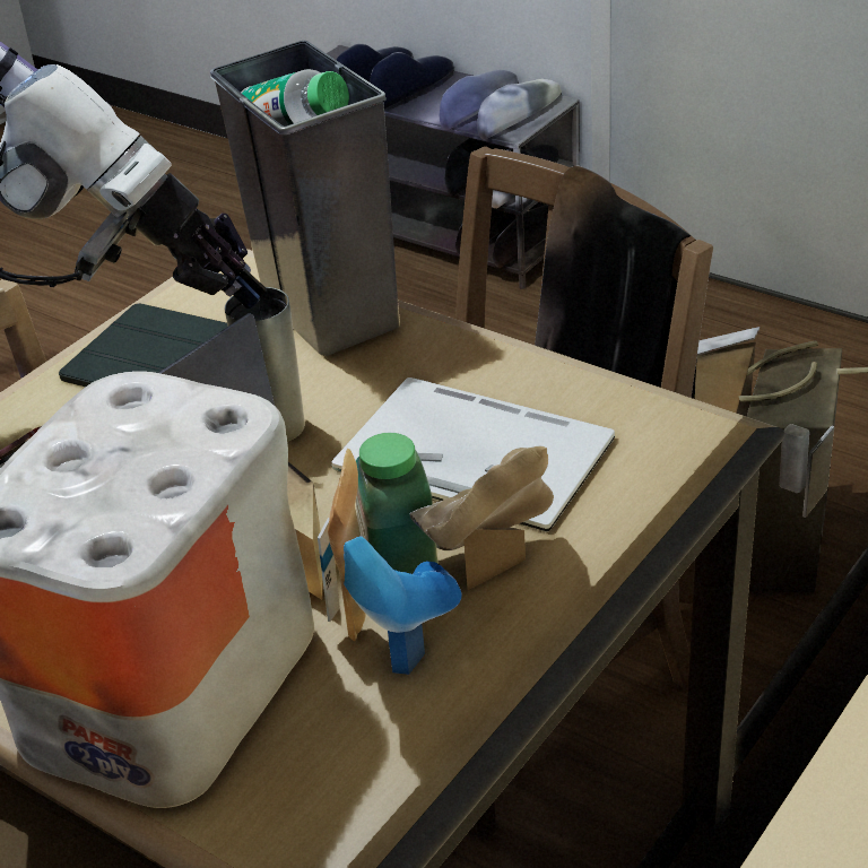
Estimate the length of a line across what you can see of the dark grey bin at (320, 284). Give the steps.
Physical size: about 41.3 cm
Opposite edges: (288, 44), (359, 343)
Apparent size = sqrt((359 - 288)^2 + (343 - 44)^2) = 307 px
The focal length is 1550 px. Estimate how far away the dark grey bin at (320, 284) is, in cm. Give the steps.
Depth = focal length * physical size / apparent size = 1550 * 41.3 / 307 = 208.5 cm
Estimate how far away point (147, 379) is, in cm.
159.8
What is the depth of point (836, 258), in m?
3.41
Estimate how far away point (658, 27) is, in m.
3.36
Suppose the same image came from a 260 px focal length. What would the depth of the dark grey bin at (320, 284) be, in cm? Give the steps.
Depth = focal length * physical size / apparent size = 260 * 41.3 / 307 = 35.0 cm
